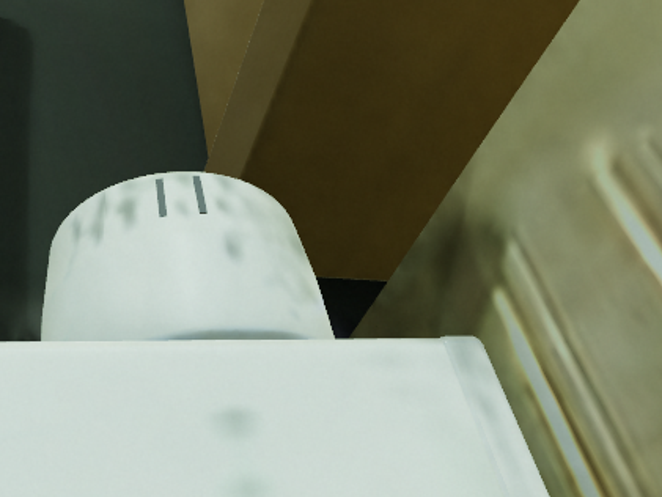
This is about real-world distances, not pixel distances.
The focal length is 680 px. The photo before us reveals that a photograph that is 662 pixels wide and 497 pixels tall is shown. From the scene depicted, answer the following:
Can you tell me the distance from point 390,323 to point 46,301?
671 mm

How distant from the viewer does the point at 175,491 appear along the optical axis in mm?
91

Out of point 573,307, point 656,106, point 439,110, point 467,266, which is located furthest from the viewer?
point 439,110

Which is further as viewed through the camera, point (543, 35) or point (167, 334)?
point (543, 35)

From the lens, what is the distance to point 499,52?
0.70 metres

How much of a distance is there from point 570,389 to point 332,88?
35.9cm

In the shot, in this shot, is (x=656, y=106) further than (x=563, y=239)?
No

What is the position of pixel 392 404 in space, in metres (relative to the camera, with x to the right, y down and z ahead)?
(0.010, 0.026, 0.113)

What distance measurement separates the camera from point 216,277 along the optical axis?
0.405 ft

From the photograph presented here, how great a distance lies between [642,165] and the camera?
0.48m

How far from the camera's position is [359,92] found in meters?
0.69

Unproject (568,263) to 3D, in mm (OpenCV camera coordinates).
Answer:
(189, 12, 545)

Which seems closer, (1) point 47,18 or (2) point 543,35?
(2) point 543,35

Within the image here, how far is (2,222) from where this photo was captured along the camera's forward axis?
2.767ft

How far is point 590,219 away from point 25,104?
0.82m

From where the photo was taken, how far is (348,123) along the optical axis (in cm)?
72.5

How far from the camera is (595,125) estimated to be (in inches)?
20.59

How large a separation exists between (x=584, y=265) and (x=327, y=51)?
30.6cm

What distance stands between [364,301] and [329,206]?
217mm

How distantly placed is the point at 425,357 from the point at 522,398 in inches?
19.74

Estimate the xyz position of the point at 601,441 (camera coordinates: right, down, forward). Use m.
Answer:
(0.201, 0.143, 0.512)

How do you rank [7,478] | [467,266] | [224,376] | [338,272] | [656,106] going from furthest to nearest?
[338,272] → [467,266] → [656,106] → [224,376] → [7,478]

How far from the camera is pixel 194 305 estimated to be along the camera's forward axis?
0.12 meters
